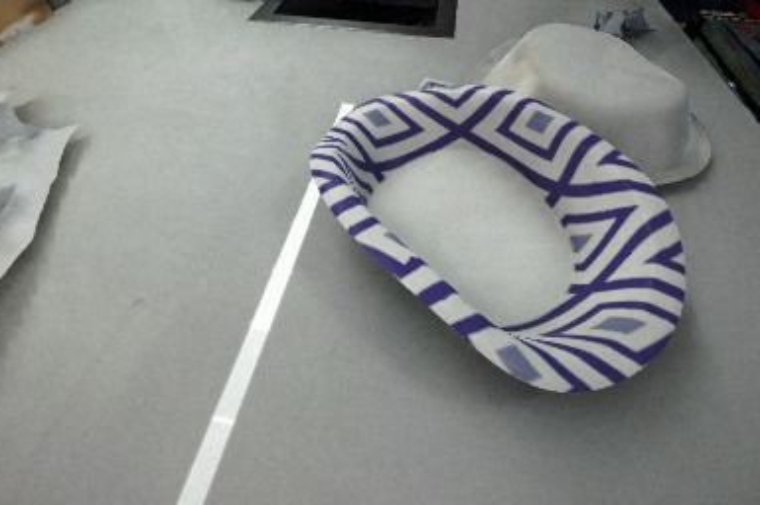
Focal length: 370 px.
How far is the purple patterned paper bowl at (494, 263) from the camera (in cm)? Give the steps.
Real size ≈ 16.9 cm
Edges: (378, 98), (661, 351)
Size in the image = √((661 − 378)² + (351 − 98)²) = 380 px
Distance from the camera = focal length × real size / size in the image = 370 × 16.9 / 380 = 16.5 cm
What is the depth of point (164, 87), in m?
0.264
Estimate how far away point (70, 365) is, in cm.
14.0
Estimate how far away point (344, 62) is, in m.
0.290
